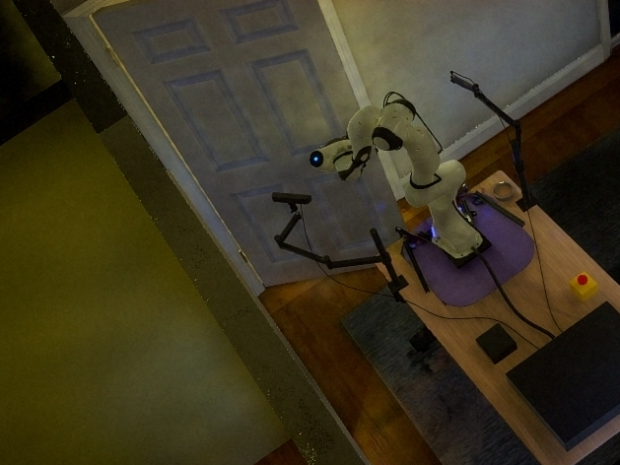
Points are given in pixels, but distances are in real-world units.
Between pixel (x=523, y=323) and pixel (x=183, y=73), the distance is 1.7 metres.
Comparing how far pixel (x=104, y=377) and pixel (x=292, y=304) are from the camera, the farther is pixel (x=292, y=304).
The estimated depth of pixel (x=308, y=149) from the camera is 4.6 metres.
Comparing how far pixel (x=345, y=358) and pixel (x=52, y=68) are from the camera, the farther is pixel (x=345, y=358).
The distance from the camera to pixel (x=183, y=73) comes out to 4.2 metres.
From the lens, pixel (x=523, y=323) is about 4.2 metres away.
